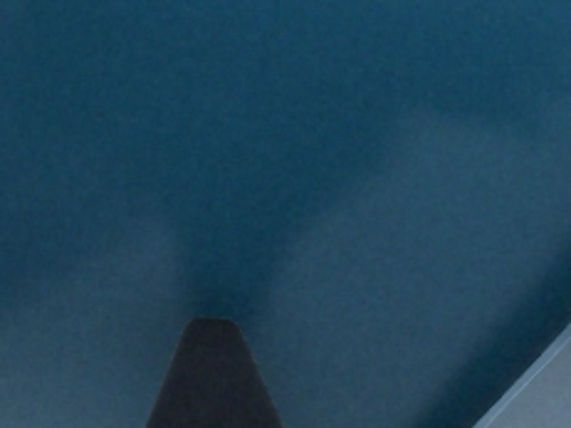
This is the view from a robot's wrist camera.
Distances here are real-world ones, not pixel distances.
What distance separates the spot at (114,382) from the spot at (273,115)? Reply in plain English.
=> The spot at (273,115) lies at a distance from the spot at (114,382) of about 41 millimetres.
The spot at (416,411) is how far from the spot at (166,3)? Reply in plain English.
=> The spot at (166,3) and the spot at (416,411) sit about 57 millimetres from each other.
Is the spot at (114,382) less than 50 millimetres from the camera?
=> Nope.
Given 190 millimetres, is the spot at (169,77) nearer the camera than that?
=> Yep.
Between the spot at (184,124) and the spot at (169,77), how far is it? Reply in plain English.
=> Measured point to point, the spot at (169,77) and the spot at (184,124) are 5 millimetres apart.
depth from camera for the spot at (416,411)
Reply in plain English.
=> The distance from the camera to the spot at (416,411) is 121 millimetres.
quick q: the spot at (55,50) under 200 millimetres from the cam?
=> Yep.
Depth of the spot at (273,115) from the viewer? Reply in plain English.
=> Looking through the camera, the spot at (273,115) is about 90 millimetres away.
